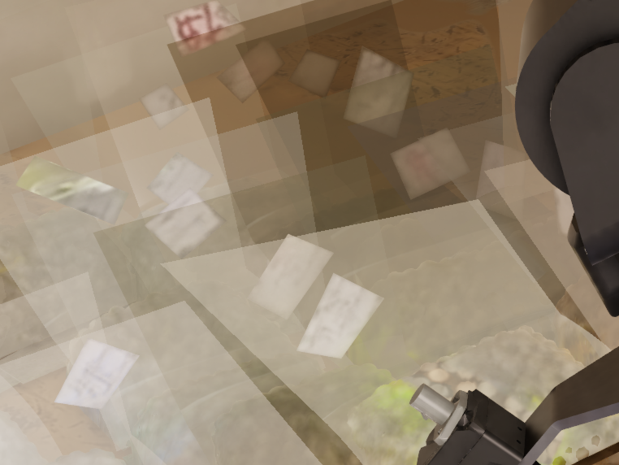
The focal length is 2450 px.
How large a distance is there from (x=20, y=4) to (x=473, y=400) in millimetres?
639

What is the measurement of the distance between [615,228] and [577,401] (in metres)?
0.071

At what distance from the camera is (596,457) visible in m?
0.877

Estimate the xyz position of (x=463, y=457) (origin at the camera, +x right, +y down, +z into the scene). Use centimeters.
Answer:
(4.4, 6.4, 69.7)

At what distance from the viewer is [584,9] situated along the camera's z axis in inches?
24.87

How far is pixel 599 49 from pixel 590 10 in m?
0.012

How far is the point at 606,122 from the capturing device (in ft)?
2.075

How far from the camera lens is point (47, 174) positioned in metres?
0.966

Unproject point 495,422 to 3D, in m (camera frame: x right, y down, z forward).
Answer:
(0.053, 0.054, 0.703)

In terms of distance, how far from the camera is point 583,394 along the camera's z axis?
696mm

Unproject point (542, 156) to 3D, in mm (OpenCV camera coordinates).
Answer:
(61, -20, 646)

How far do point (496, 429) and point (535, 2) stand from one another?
0.121 meters

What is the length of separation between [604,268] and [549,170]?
0.038 m

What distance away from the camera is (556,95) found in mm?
631

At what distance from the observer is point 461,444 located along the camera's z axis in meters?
0.694

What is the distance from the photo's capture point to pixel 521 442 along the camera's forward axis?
2.306 ft

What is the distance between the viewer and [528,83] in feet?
2.100
